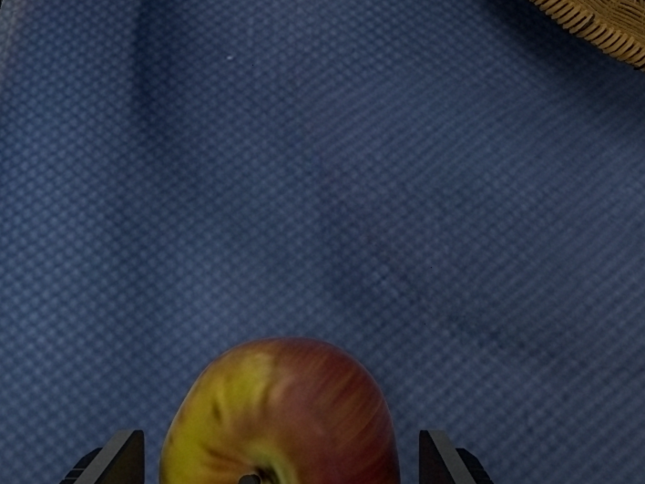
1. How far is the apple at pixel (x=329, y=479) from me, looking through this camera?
121 mm
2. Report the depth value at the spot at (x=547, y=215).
214 mm
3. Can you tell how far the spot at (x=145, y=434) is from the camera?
193 mm
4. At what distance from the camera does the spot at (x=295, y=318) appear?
203 mm
